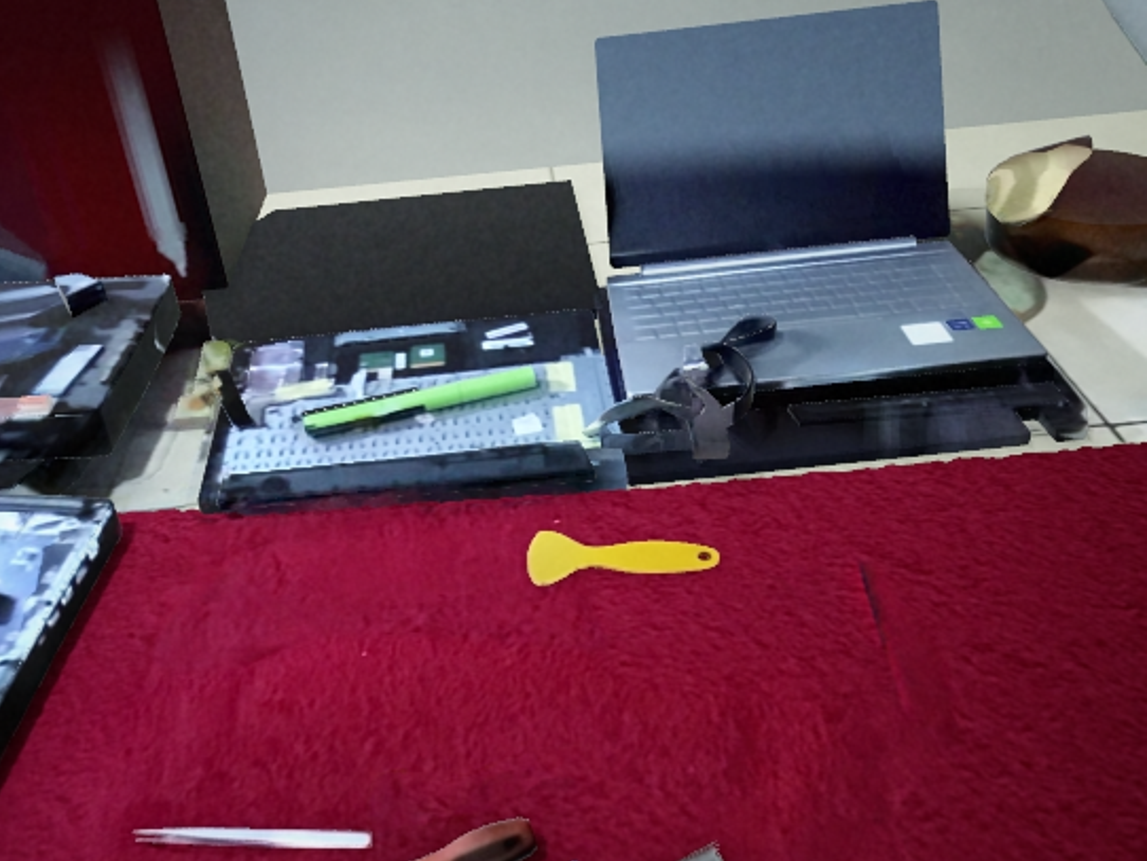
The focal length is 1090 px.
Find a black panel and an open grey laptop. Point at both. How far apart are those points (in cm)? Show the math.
Black panel: at (392, 257), depth ≈ 116.7 cm
Open grey laptop: at (714, 147), depth ≈ 101.4 cm
Difference in the image plane ≈ 32.1 cm
Depth difference = 116.7 - 101.4 = 15.3 cm
Distance = √(difference in the image plane² + depth difference²) = √(32.1² + 15.3²) = 35.6 cm
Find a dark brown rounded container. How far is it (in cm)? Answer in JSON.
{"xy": [1044, 202], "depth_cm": 97.1}
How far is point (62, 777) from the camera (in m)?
0.644
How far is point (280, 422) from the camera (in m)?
0.914
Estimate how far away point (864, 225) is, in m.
1.008
